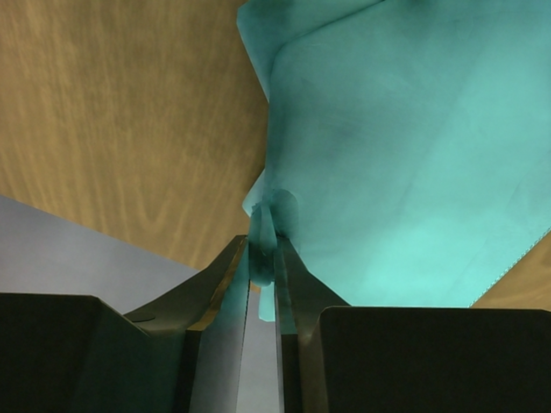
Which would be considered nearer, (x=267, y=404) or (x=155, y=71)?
(x=155, y=71)

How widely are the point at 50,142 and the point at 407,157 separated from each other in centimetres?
15.3

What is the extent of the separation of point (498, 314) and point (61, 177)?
0.214m

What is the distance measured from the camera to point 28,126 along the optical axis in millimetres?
185

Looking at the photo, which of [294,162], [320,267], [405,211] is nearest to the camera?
[294,162]

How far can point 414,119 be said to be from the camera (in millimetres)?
110

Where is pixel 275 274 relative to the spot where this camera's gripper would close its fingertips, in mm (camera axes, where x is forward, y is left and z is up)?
(-38, -4, -9)

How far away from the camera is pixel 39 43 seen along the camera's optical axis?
14.8 centimetres

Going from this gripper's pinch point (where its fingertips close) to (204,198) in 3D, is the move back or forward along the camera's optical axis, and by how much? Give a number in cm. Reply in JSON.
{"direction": "forward", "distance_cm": 4.9}

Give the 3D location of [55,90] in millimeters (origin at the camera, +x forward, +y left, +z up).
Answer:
(164, 83, 44)

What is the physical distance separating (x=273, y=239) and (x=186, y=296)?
1.77 inches

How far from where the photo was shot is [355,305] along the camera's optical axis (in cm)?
20.3

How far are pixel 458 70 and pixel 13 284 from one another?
275mm

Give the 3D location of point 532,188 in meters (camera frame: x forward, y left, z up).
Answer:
(0.128, -0.076, 0.005)

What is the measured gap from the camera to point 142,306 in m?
0.084

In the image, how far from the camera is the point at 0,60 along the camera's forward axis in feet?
0.522

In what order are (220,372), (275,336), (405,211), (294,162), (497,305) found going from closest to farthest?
(220,372) → (294,162) → (405,211) → (497,305) → (275,336)

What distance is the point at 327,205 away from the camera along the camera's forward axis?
13.9 cm

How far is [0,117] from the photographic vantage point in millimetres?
186

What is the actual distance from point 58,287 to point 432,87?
25.7 cm

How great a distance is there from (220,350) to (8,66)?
14.0 cm

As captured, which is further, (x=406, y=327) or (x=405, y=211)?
(x=405, y=211)

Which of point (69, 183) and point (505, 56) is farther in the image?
point (69, 183)

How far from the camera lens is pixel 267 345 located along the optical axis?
0.294 m

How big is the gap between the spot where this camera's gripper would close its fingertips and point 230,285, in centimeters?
4.8

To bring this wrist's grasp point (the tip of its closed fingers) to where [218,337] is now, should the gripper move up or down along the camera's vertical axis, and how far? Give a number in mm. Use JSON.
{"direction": "down", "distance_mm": 18}

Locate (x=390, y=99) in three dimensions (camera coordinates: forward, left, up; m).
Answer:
(0.103, -0.027, 0.025)
